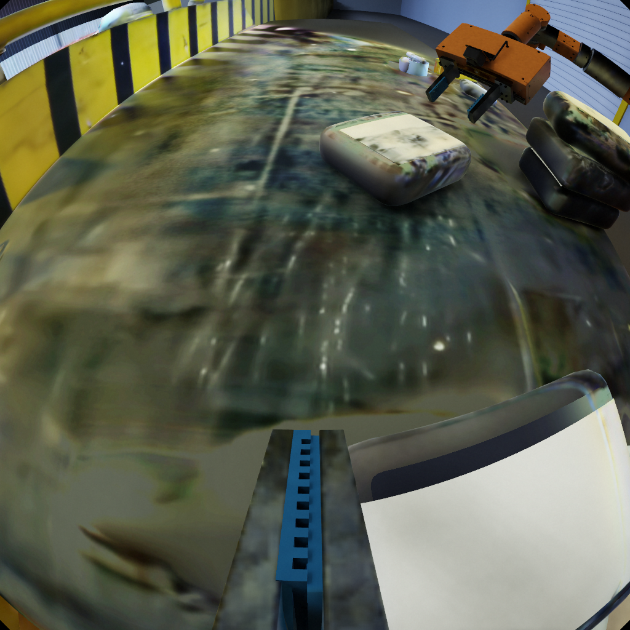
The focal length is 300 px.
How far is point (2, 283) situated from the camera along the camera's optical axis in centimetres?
28.9

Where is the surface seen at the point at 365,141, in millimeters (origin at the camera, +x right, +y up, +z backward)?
(58, 198, -303)

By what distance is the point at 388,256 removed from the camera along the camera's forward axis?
286 millimetres

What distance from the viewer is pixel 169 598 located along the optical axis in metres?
0.13

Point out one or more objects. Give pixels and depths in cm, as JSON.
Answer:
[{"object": "rounded rectangular block", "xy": [582, 120], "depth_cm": 21.8}]

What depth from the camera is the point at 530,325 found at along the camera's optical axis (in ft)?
0.80

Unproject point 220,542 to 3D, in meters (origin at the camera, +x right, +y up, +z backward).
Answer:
(-0.066, -0.158, -0.162)

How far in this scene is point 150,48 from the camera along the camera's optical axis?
2.231ft

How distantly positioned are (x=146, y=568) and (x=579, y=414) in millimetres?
292

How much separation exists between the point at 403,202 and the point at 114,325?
327 mm

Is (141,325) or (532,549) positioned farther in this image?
(141,325)

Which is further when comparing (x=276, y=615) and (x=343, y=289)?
(x=343, y=289)

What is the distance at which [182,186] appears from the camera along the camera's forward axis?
35.7cm

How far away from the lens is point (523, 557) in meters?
0.07

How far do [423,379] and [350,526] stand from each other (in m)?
0.20

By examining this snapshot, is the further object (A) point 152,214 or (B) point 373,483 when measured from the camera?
(A) point 152,214

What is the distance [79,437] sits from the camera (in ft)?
0.64

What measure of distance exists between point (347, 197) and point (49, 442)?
410 millimetres
